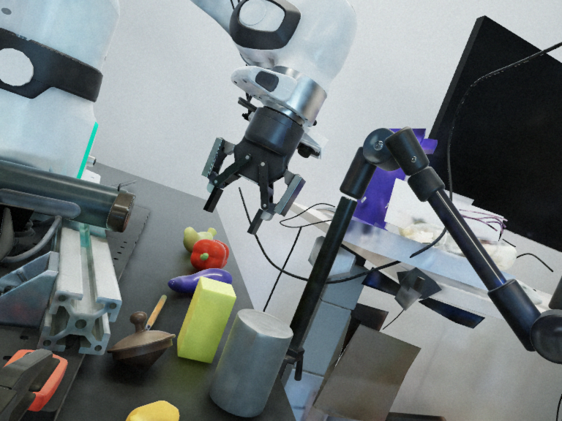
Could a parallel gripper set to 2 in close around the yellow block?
Yep
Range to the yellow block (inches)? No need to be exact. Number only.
13
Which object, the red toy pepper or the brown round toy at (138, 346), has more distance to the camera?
red toy pepper
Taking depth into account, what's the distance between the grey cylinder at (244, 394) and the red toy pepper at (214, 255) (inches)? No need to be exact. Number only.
12
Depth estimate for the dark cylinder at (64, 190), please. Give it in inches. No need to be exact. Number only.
15
